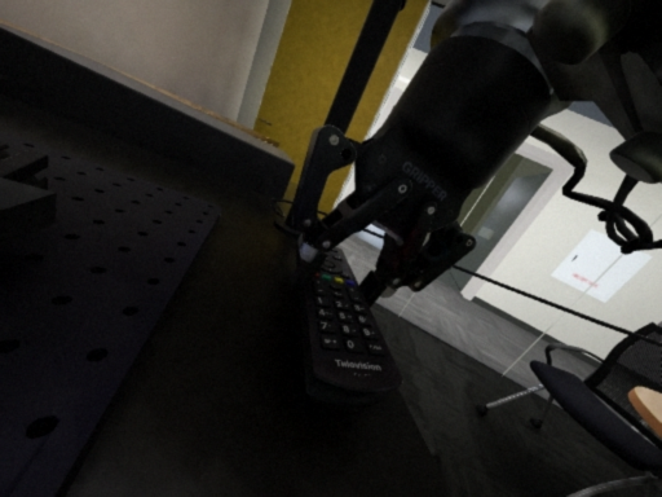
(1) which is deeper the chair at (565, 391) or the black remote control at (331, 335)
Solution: The chair.
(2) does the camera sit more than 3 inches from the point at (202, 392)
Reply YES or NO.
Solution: YES.
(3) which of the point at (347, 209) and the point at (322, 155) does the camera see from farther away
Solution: The point at (347, 209).
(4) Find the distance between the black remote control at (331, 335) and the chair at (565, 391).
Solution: Approx. 68.6 inches.
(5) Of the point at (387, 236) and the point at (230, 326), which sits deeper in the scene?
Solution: The point at (387, 236).
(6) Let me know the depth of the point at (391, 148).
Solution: Approx. 5.2 inches.
